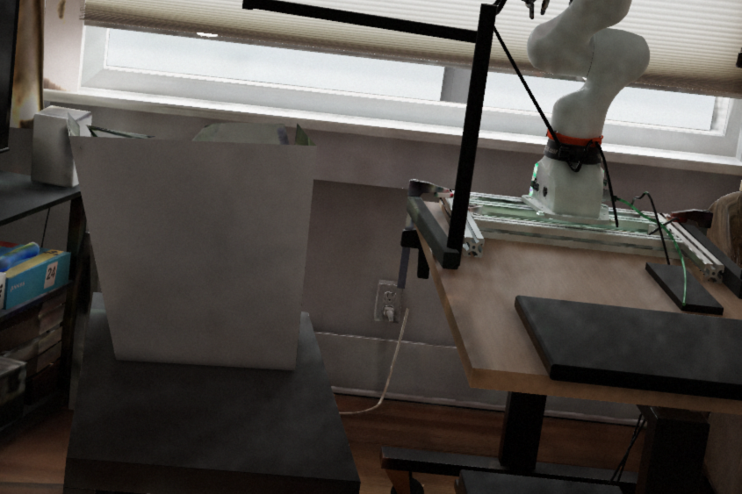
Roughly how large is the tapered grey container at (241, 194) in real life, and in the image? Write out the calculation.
Real size: about 43.0 cm
Edge pixels: (181, 364), (191, 140)
Size in the image = sqrt((191 - 181)^2 + (364 - 140)^2) = 224 px
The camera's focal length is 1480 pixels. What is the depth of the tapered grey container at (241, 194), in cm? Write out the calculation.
Depth = focal length * real size / size in the image = 1480 * 43.0 / 224 = 284.1 cm
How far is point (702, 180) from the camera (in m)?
3.887
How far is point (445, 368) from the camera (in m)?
4.074
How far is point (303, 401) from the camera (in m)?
2.701
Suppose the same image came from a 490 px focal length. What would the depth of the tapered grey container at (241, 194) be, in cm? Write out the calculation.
Depth = focal length * real size / size in the image = 490 * 43.0 / 224 = 94.1 cm
